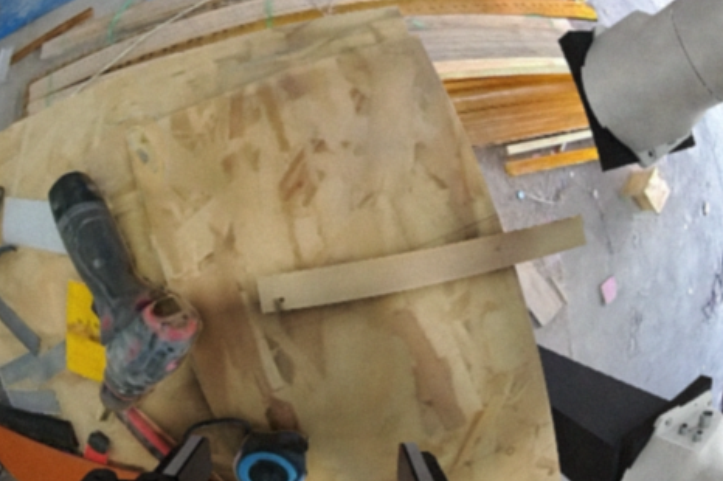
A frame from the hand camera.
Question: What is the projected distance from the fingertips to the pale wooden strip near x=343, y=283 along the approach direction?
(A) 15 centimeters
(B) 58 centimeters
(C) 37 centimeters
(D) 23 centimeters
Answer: A

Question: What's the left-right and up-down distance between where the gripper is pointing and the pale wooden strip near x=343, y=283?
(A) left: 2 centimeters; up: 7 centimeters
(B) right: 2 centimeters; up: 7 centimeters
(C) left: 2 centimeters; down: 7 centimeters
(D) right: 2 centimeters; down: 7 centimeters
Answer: B

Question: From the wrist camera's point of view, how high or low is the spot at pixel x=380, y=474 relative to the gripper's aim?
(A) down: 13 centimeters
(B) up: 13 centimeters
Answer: A

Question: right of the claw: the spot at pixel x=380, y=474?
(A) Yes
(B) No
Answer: A

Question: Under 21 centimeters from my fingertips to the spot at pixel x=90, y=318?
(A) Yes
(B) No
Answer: B

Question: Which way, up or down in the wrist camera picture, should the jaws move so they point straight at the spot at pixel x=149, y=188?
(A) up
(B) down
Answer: A

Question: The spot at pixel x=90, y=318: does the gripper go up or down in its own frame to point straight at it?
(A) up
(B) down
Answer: A

